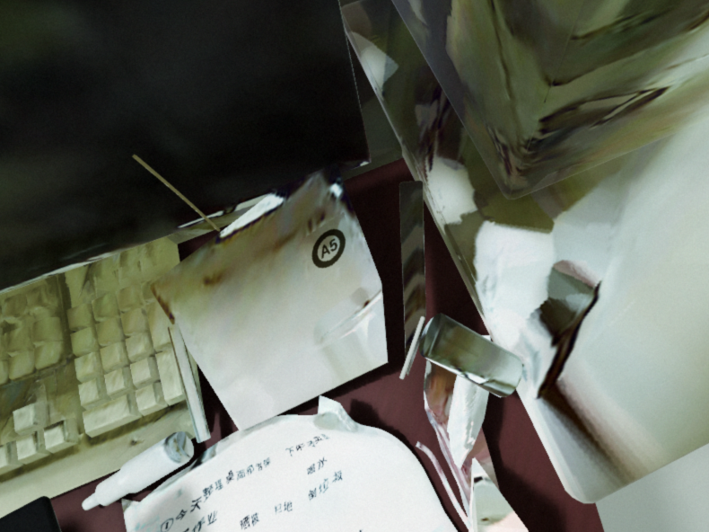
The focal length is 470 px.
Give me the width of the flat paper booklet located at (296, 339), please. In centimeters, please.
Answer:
15.3
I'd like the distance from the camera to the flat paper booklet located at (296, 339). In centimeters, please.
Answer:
34.2
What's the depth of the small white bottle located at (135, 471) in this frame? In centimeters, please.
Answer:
32.3
